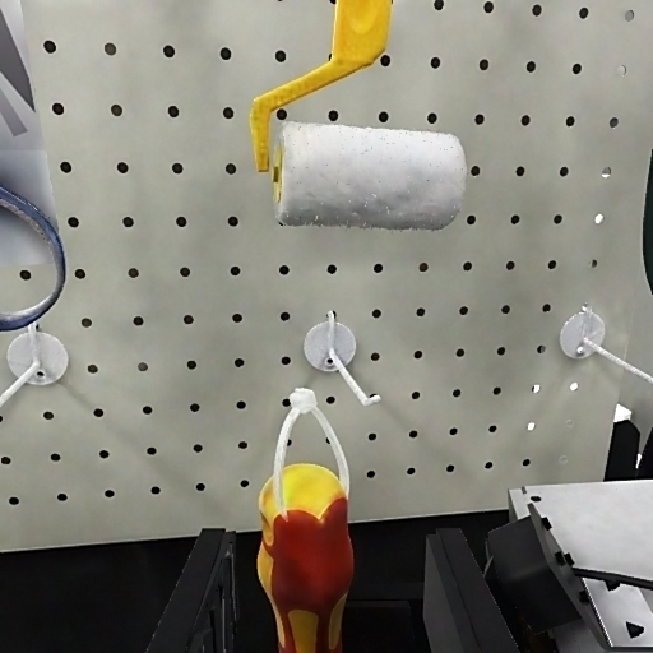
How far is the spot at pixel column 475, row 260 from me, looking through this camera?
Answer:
Looks like 12.7 in.
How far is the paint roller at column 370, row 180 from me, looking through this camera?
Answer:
Looks like 8.2 in.
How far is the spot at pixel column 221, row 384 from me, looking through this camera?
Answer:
Looks like 12.7 in.
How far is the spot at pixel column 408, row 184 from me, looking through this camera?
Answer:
Looks like 8.3 in.
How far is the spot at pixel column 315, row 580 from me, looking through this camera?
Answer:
Looks like 6.3 in.
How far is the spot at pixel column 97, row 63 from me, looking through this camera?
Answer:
Looks like 10.3 in.
